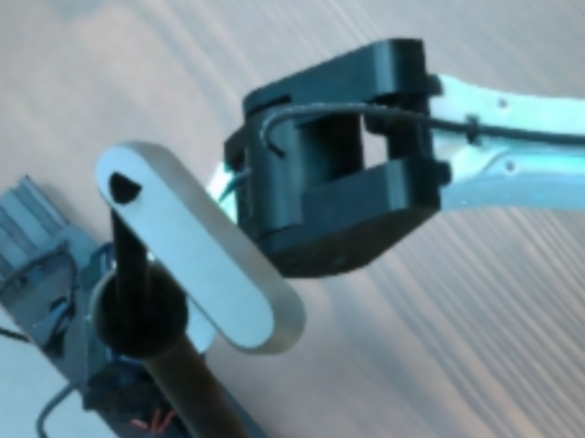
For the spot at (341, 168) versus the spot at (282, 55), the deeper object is the spot at (282, 55).
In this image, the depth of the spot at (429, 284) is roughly 2.0 metres.
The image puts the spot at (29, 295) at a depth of 2.0 metres.
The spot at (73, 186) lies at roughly 2.1 metres from the camera.
